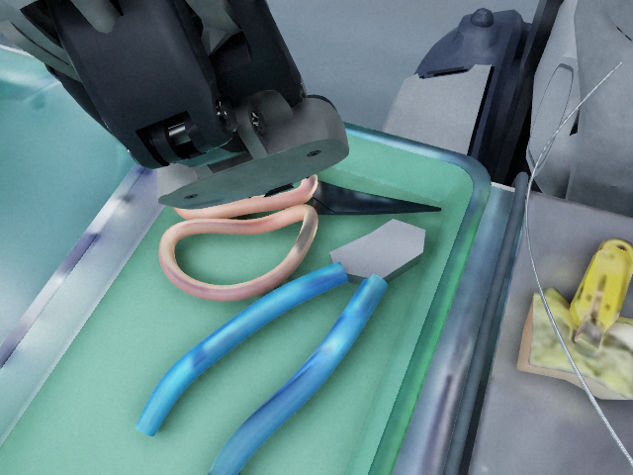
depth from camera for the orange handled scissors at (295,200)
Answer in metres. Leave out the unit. 0.231
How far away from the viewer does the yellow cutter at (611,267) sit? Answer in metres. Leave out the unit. 0.196
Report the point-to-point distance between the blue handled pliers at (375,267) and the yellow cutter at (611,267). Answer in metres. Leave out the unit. 0.097
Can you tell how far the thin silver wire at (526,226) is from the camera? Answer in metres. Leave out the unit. 0.142
